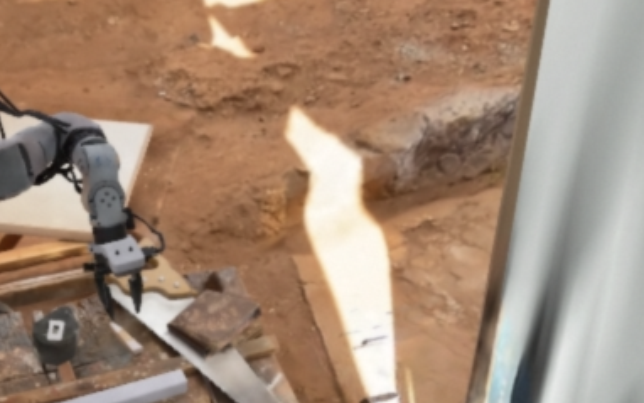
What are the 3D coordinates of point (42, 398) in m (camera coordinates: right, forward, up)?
(-0.403, 1.931, -0.285)

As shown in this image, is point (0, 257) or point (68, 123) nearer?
point (68, 123)

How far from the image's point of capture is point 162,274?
2.137 metres

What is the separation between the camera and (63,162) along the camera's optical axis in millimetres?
2030

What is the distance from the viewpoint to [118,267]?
189.5 cm

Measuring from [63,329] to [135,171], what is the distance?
33.11 inches

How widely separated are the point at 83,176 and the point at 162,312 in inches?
10.35

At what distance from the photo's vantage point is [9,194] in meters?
1.889

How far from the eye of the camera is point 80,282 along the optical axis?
2.620 meters

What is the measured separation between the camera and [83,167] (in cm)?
194.0

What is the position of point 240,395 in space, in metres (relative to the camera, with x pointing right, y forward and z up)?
(-0.120, 1.958, -0.285)

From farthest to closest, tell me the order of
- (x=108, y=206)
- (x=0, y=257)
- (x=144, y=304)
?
1. (x=0, y=257)
2. (x=144, y=304)
3. (x=108, y=206)

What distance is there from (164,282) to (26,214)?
2.225ft

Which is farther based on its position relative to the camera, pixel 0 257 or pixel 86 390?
pixel 0 257

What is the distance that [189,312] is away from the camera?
2056 millimetres

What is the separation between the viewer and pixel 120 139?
287.7cm

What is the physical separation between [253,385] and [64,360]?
0.286 metres
